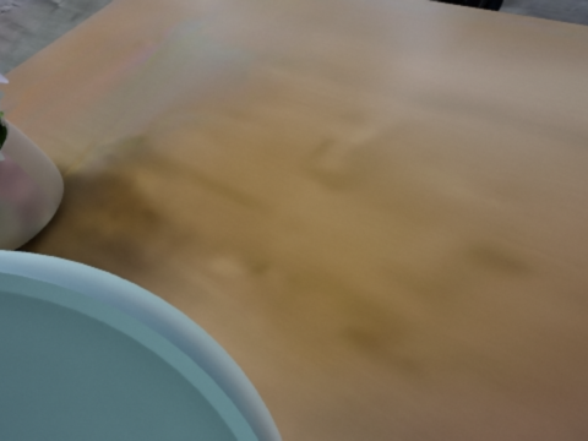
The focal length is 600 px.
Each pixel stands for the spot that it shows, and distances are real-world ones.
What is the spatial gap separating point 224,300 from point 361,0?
39.8 centimetres

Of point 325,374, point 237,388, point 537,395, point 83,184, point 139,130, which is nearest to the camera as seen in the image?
point 237,388

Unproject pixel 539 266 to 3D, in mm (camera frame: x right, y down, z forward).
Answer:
(157, 29, 377)

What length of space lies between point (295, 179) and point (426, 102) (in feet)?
0.441

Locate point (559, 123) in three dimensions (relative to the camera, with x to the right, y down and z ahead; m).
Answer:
(0.205, -0.075, 0.457)

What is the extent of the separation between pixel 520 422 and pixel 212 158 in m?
0.333

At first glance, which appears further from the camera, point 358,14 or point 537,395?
point 358,14

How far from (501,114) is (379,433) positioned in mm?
279

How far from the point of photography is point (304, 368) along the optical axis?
371 mm

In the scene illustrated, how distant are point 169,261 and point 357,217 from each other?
0.481ft

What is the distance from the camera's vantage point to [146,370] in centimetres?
9.0

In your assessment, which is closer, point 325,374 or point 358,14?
point 325,374

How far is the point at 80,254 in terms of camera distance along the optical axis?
492 mm

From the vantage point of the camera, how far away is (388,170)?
468mm

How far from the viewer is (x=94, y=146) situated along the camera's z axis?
59.1cm

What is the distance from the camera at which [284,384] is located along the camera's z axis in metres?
0.367

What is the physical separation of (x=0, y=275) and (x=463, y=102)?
47.3 centimetres

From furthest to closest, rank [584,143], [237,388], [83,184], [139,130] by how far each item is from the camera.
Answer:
1. [139,130]
2. [83,184]
3. [584,143]
4. [237,388]

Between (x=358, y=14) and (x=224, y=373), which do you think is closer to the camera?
(x=224, y=373)

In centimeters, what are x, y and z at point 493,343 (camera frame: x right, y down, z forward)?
(11.8, 7.3, 35.0)

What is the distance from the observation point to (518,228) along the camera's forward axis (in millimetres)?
400

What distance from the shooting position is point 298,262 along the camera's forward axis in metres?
0.429

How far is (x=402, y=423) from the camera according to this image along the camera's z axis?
332 millimetres
